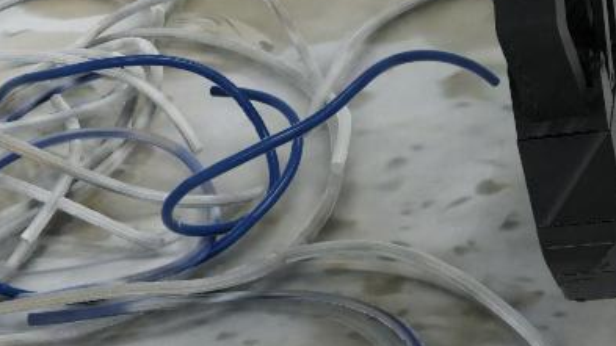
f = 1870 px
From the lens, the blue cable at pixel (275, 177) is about 76 cm away.
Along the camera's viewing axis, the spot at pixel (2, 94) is 81 cm out.
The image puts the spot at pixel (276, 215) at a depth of 75 cm.
